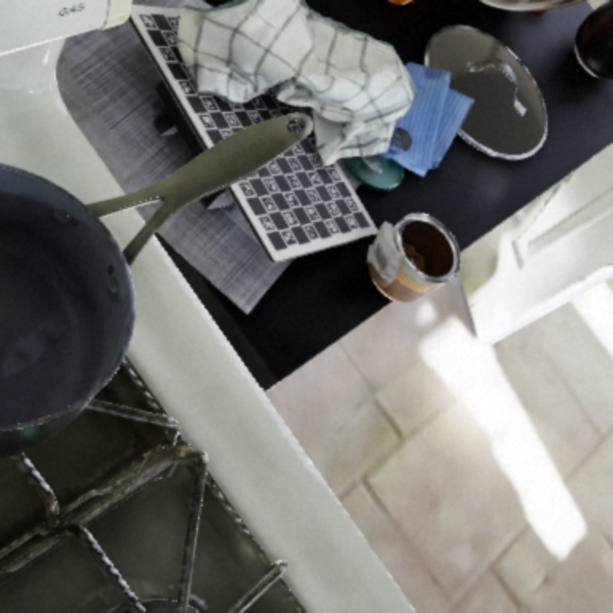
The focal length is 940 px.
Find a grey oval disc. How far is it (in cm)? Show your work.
Pixel: (473, 51)
Edges: (456, 25), (521, 159)
Apparent size = sqrt((521 - 456)**2 + (159 - 25)**2) = 149 px
True size ~ 20.9 cm
Distance = focal length * true size / apparent size = 940 * 20.9 / 149 = 131.9 cm
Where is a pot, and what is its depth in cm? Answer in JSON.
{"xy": [53, 337], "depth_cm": 61.7}
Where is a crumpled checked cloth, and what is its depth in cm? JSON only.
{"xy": [350, 123], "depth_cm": 107.5}
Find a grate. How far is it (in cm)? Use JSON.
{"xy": [53, 505], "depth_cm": 58.1}
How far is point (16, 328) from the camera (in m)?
0.607
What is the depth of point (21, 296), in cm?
61.7
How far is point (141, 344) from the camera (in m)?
0.691
